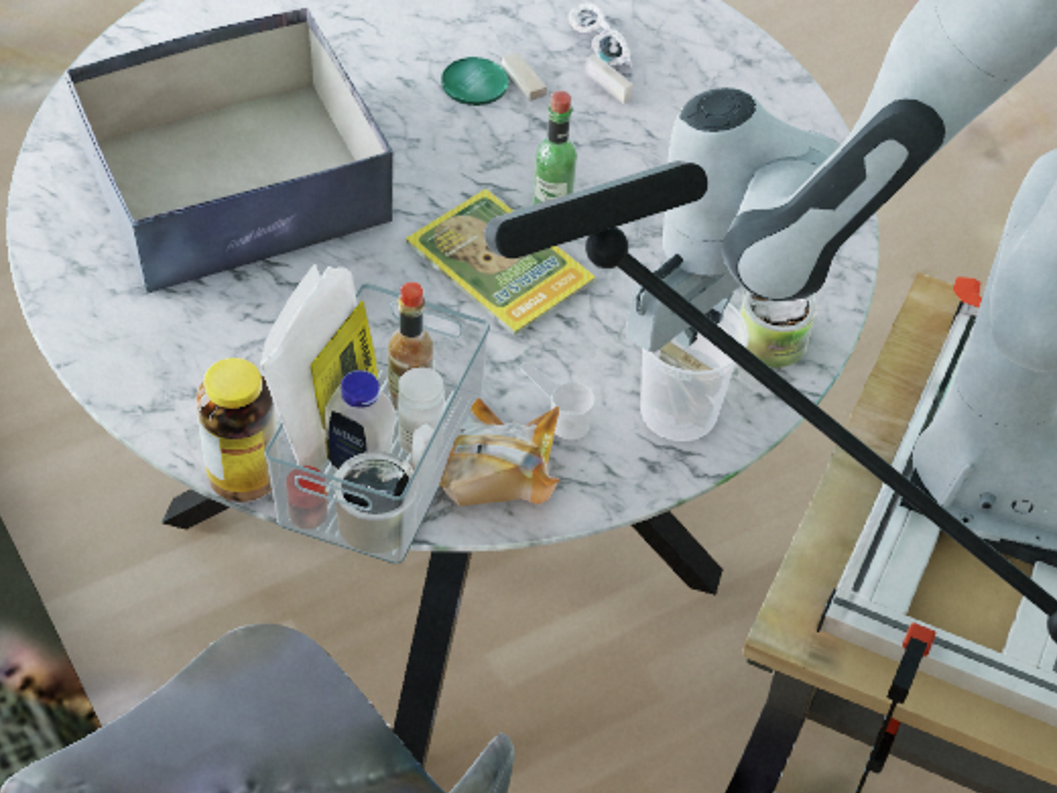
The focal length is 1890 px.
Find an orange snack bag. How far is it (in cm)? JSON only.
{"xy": [505, 450], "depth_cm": 195.4}
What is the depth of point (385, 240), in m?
2.22
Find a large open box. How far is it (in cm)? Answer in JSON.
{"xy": [175, 163], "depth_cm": 226.9}
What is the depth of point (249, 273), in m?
2.18
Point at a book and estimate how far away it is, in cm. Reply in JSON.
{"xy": [555, 275], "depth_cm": 219.8}
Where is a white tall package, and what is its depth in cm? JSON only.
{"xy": [279, 360], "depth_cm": 184.1}
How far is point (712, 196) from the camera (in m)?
1.78
